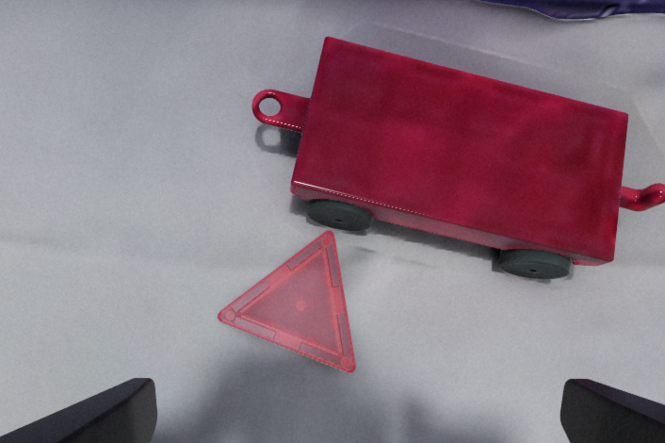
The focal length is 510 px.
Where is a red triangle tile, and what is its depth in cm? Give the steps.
Location: (311, 323)
Edge pixels: (219, 321), (345, 300)
Span in pixels = √((345 − 219)² + (321 − 300)²) = 128 px
Real span ≈ 6.3 cm
Distance from the camera = focal length × real span ÷ span in pixels = 510 × 6.3 ÷ 128 = 25.1 cm
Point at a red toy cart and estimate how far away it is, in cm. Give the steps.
Location: (364, 108)
Edge pixels: (252, 112), (640, 211)
Span in pixels = √((640 − 252)² + (211 − 112)²) = 400 px
Real span ≈ 19.5 cm
Distance from the camera = focal length × real span ÷ span in pixels = 510 × 19.5 ÷ 400 = 24.9 cm
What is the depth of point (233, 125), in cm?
27.0
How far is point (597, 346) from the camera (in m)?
0.267
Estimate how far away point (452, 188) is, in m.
0.231
